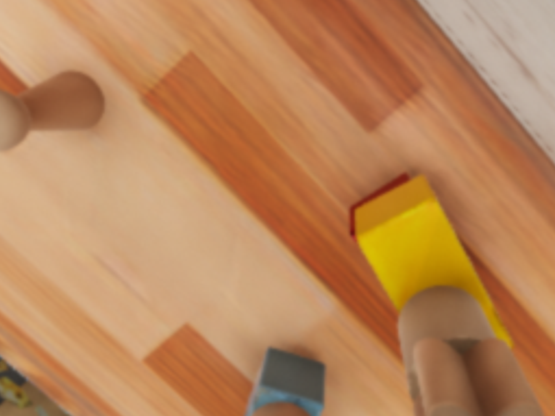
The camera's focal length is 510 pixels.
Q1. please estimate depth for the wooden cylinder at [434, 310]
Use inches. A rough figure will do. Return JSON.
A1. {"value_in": 6}

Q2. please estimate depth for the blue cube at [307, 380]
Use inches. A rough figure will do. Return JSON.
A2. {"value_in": 9}

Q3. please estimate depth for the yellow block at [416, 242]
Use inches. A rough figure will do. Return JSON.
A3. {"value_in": 6}

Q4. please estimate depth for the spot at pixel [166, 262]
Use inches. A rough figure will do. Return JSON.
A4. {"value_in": 9}

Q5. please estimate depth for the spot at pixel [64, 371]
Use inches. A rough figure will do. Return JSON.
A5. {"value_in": 10}

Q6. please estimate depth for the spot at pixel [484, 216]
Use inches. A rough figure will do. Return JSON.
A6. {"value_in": 8}

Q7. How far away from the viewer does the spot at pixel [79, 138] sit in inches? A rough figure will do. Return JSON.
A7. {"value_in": 9}

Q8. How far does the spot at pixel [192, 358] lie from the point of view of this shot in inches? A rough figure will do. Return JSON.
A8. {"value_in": 10}

